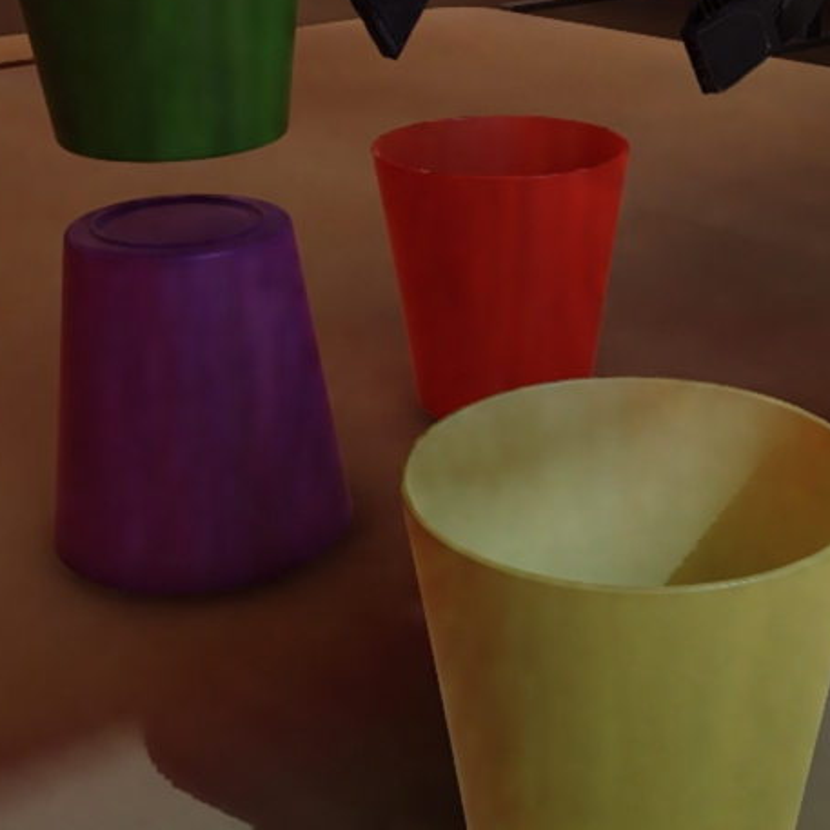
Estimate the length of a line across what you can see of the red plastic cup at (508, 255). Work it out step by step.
Actual span ~ 6.5 cm
Opposite edges: (395, 277), (615, 235)
Span in pixels = sqrt((615 - 395)**2 + (277 - 235)**2) = 224 px
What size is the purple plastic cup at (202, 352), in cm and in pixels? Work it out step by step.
Actual span ~ 9.8 cm
Opposite edges: (202, 194), (202, 592)
Span in pixels = 592 - 194 = 398 px
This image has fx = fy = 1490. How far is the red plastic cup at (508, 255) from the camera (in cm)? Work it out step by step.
Depth = focal length * actual span / span in pixels = 1490 * 6.5 / 224 = 43.2 cm
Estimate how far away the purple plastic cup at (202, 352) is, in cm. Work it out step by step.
Depth = focal length * actual span / span in pixels = 1490 * 9.8 / 398 = 36.7 cm
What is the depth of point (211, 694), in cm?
31.7
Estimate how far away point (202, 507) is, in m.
0.349
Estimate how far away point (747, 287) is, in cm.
56.4
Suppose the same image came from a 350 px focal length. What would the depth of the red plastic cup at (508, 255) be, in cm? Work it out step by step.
Depth = focal length * actual span / span in pixels = 350 * 6.5 / 224 = 10.2 cm
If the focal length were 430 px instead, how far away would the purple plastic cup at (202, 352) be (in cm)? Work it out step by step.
Depth = focal length * actual span / span in pixels = 430 * 9.8 / 398 = 10.6 cm
